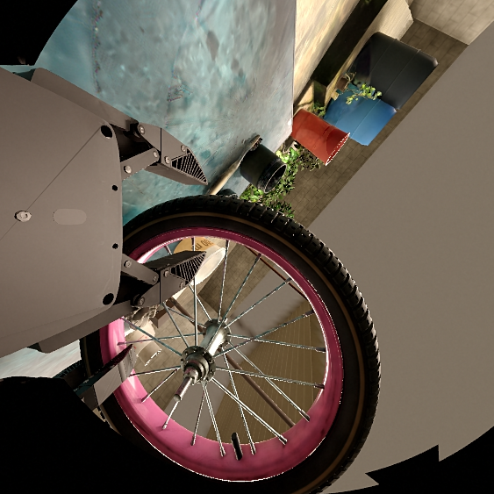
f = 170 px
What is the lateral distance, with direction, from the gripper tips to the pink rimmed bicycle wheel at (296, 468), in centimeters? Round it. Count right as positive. +11
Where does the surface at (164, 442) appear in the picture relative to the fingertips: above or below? below
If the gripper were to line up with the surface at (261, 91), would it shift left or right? right
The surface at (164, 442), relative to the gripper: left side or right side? left
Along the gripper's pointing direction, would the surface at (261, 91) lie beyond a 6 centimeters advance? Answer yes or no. yes
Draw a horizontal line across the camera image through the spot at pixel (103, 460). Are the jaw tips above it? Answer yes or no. yes
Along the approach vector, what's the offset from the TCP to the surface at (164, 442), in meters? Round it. 0.01
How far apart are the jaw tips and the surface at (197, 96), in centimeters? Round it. 14
